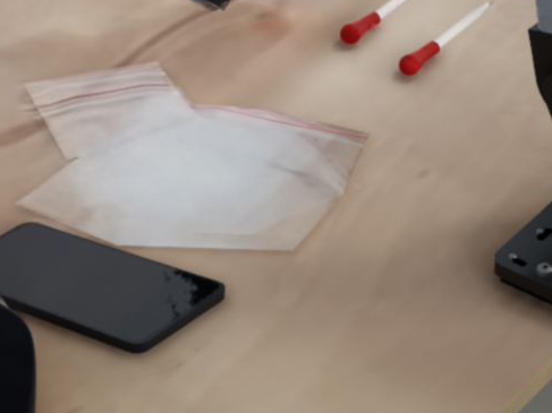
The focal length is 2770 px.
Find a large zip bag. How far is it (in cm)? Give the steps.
Pixel: (172, 166)
Edges: (57, 171), (349, 180)
Span in the image = √((349 - 57)² + (180 - 171)²) = 292 px
Actual span ≈ 19.8 cm
Depth = focal length · actual span / span in the image = 2770 · 19.8 / 292 = 187.8 cm
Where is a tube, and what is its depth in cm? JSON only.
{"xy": [461, 24], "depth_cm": 201.9}
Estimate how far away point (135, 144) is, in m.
1.909
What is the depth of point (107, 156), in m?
1.900
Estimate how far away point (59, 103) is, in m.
1.947
